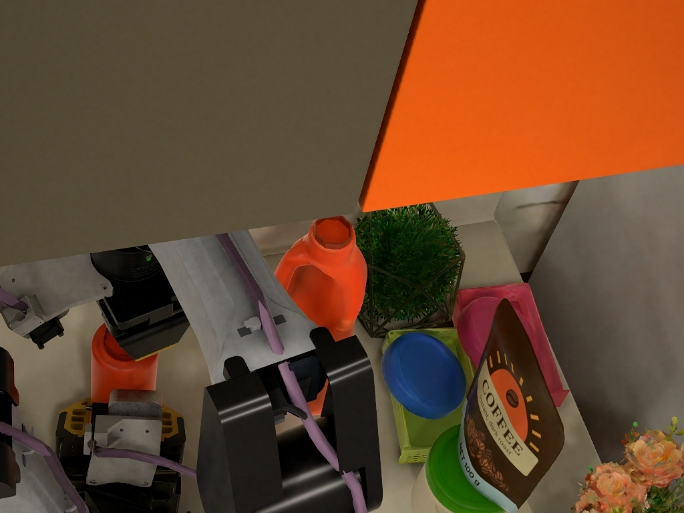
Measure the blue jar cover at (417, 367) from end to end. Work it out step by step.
Real span ~ 8.4 cm
Edges: (394, 340), (453, 410)
Span in the image = sqrt((453 - 394)**2 + (410 - 340)**2) = 92 px
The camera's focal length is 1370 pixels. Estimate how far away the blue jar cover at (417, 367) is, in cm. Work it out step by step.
Distance = focal length * real span / span in the image = 1370 * 8.4 / 92 = 125.1 cm
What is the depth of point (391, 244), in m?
1.271
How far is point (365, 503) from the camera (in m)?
0.794
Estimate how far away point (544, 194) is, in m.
1.435
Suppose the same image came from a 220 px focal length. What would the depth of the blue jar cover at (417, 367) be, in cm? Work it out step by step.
Distance = focal length * real span / span in the image = 220 * 8.4 / 92 = 20.1 cm
